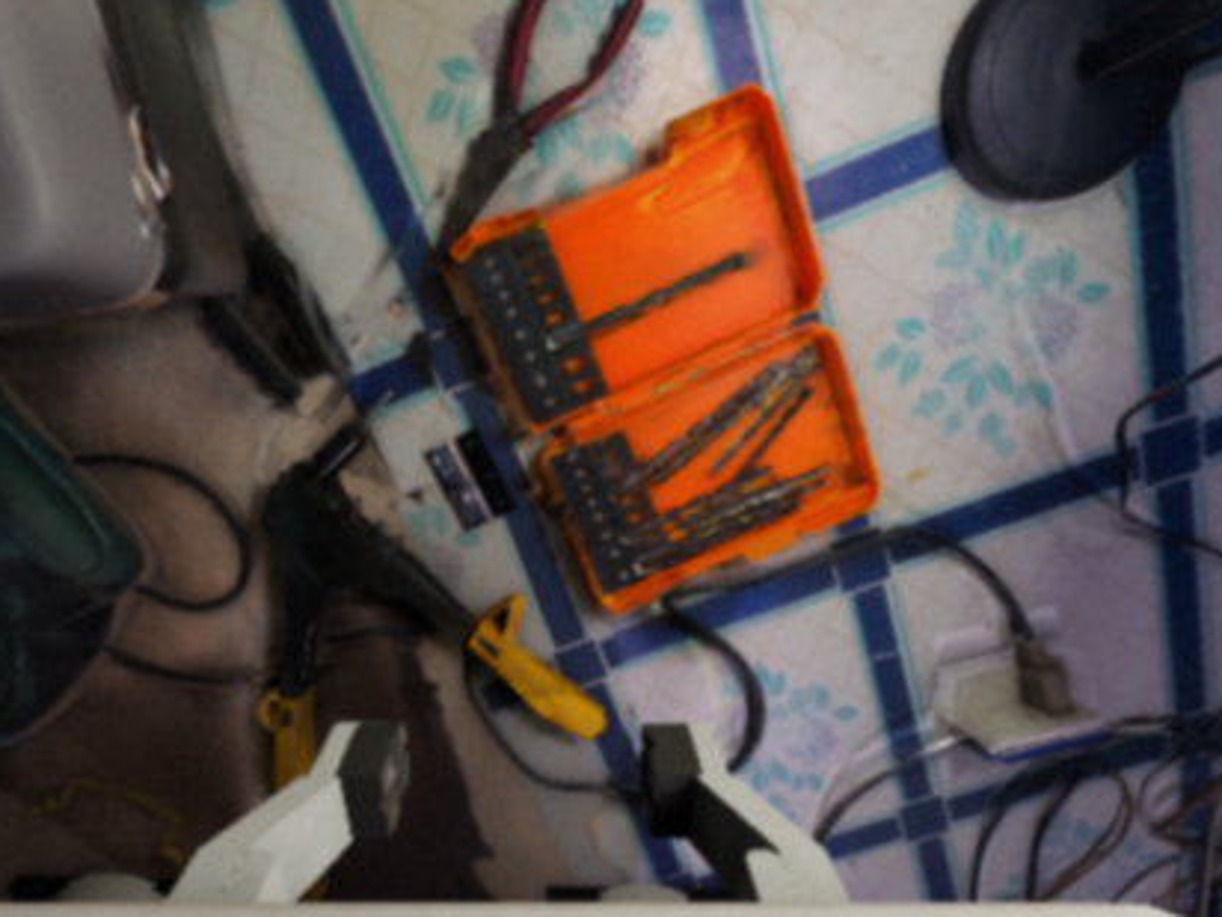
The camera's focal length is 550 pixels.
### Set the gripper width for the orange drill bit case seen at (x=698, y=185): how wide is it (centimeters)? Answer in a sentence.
The real width of the orange drill bit case seen at (x=698, y=185) is roughly 19.7 cm.

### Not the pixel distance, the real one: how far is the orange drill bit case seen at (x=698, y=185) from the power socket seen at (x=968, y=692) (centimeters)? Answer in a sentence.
A straight line from the orange drill bit case seen at (x=698, y=185) to the power socket seen at (x=968, y=692) would be 40.7 cm long.

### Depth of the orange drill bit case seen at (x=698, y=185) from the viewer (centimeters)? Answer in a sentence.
Along the camera's viewing axis, the orange drill bit case seen at (x=698, y=185) is 34.0 cm out.

